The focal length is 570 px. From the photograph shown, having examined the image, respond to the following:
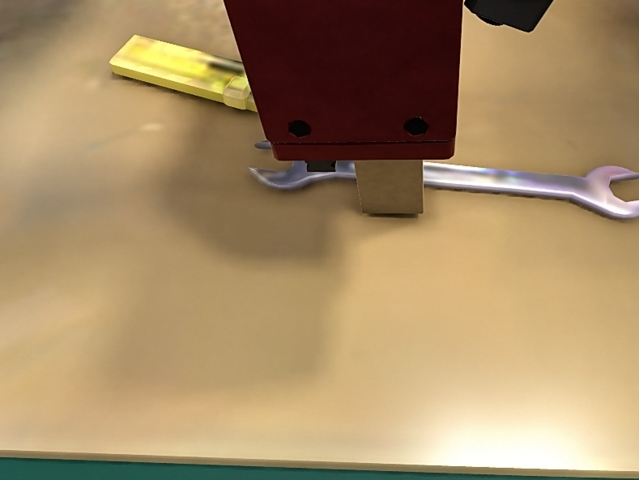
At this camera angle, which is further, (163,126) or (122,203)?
(163,126)

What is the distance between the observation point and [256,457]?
0.592ft

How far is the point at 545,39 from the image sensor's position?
30.5 centimetres

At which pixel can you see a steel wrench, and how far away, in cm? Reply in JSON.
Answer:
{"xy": [543, 185], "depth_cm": 23.9}

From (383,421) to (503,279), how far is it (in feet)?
0.240

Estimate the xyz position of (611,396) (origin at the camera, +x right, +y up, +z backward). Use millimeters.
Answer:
(98, -53, -189)

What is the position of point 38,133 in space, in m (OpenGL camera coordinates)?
(-0.128, 0.049, -0.267)

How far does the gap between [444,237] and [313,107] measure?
12.2cm

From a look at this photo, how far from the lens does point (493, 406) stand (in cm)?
18.8

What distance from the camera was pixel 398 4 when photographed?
0.100 m

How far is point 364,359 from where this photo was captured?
19.9 cm

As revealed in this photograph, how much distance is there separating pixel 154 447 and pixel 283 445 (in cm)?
4.1

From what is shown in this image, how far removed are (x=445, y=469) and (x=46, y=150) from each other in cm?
21.3

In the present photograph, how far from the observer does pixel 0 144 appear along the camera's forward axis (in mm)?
263

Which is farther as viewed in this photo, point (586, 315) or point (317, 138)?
point (586, 315)

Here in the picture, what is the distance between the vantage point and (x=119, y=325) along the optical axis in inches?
8.22

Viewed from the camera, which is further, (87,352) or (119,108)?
(119,108)

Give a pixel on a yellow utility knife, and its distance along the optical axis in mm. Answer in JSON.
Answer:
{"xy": [170, 70], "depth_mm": 277}

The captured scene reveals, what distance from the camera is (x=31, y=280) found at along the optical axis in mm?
221
